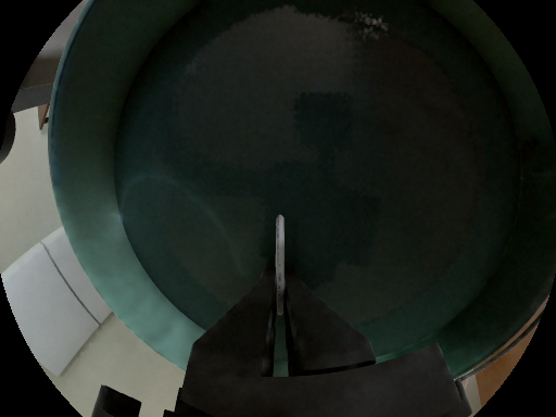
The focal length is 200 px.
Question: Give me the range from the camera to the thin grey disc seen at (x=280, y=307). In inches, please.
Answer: 3.5 inches.

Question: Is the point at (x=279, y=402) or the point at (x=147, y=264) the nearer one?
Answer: The point at (x=279, y=402).

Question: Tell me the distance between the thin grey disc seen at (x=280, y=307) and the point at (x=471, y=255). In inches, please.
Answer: 4.3 inches.

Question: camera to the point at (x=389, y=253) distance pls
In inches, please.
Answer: 3.1 inches.

